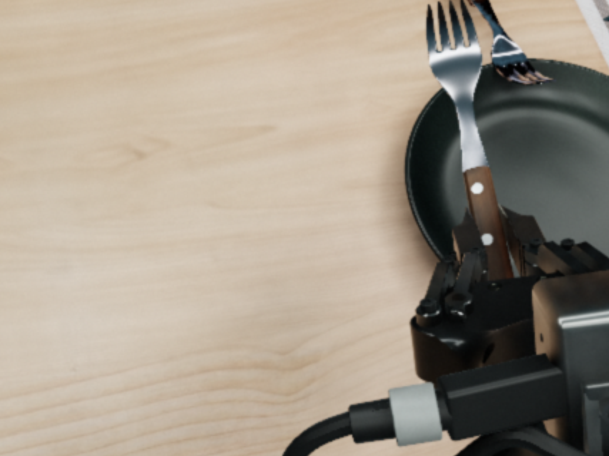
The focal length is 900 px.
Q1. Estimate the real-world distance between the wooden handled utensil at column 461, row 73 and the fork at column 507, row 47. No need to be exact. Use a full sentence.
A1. The distance separating the wooden handled utensil at column 461, row 73 and the fork at column 507, row 47 is roughly 19 centimetres.

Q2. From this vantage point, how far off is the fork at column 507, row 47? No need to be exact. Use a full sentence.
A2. From the viewpoint of this photo, the fork at column 507, row 47 is 63 centimetres away.

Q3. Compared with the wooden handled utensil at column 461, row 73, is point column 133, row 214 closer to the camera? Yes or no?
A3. no

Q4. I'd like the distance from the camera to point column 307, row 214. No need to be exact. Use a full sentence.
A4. Point column 307, row 214 is at a depth of 58 centimetres.

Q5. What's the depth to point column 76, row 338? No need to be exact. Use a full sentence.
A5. Looking through the camera, point column 76, row 338 is about 52 centimetres away.

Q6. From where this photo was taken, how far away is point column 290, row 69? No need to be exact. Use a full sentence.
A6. Point column 290, row 69 has a depth from the camera of 64 centimetres.

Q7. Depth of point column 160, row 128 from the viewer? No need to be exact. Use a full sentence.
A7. The distance from the camera to point column 160, row 128 is 60 centimetres.

